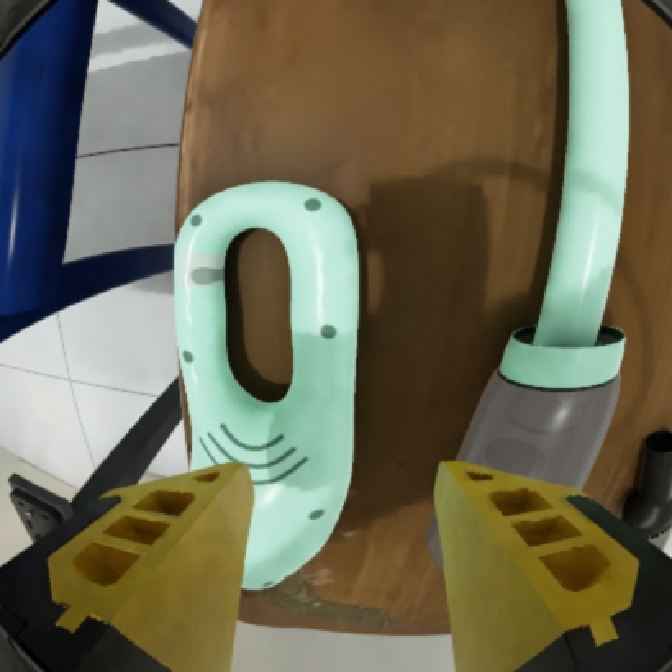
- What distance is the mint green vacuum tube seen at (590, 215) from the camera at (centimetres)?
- Approximately 12.5 centimetres.
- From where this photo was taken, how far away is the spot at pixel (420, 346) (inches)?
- The spot at pixel (420, 346) sits about 7.7 inches away.
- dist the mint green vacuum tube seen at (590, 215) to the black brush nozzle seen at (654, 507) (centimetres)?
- About 26.0 centimetres apart.
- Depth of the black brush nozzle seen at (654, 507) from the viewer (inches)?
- 7.8 inches from the camera.
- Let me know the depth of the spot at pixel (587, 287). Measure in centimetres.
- The depth is 13.3 centimetres.
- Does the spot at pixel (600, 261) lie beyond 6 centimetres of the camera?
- yep
